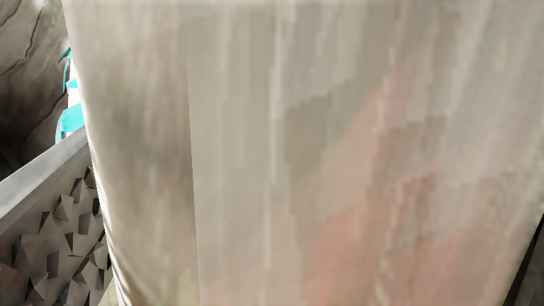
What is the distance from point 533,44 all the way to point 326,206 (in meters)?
0.02

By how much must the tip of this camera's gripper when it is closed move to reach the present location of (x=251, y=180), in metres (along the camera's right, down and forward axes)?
(-0.004, -0.002, -0.044)

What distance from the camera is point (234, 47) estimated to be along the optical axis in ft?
0.08

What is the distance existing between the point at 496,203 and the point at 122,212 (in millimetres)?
34

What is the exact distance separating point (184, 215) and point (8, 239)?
21 millimetres

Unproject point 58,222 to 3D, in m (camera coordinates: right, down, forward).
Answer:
(-0.027, 0.009, 0.047)

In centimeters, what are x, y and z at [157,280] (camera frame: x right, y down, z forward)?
(-1.2, 1.3, 3.8)

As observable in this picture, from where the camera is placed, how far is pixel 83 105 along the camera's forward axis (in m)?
0.04

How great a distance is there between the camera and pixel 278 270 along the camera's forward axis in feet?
0.10

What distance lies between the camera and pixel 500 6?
2.2cm

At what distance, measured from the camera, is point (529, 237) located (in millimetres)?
39

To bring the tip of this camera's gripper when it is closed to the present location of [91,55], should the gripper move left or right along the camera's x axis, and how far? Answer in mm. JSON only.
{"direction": "left", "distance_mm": 17}

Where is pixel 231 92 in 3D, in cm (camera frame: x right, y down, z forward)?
(-0.3, -0.4, 2.5)

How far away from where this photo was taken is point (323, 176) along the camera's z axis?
2.6cm

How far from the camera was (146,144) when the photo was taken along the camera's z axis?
0.03m

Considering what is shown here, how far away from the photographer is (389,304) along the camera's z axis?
0.110 feet

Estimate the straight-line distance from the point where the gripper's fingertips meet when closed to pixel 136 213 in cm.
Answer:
3.9

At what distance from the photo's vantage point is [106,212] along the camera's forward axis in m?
0.04

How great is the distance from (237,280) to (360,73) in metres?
0.02
